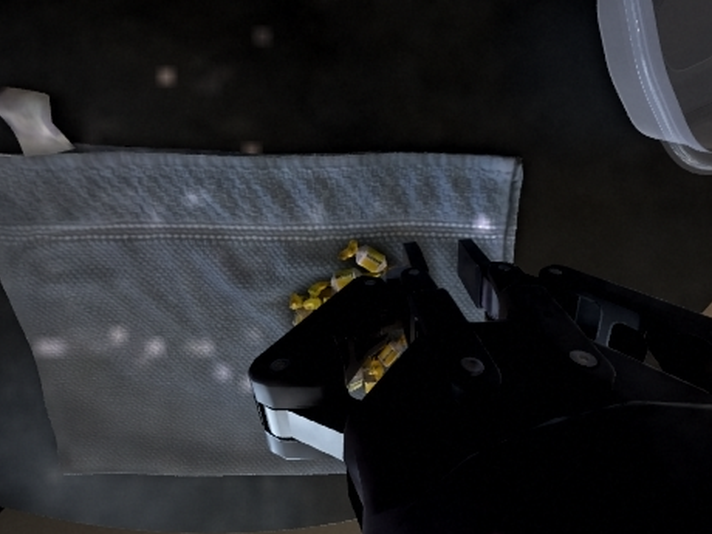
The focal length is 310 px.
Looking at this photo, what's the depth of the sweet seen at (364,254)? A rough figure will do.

Close to 0.24 m.

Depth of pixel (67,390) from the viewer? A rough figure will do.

I'd say 0.34 m.

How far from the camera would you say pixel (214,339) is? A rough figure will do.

About 0.30 m from the camera.

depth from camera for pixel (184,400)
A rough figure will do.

I'd say 0.34 m.

